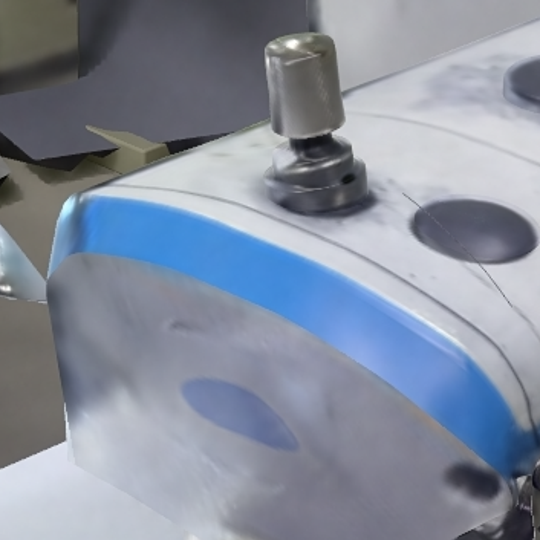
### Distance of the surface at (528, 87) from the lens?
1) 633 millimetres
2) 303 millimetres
1

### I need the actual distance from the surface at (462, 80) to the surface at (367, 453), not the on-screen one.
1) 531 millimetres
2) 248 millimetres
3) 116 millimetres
3

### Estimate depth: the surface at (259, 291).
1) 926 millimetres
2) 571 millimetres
2

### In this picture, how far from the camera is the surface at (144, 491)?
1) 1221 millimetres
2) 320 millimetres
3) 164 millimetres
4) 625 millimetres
4

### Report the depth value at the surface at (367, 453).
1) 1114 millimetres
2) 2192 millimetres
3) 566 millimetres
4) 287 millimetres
3

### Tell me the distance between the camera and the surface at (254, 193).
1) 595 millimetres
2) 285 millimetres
1

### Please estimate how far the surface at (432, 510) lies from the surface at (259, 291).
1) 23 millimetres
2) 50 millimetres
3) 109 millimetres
2

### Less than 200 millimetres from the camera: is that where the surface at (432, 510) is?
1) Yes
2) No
2

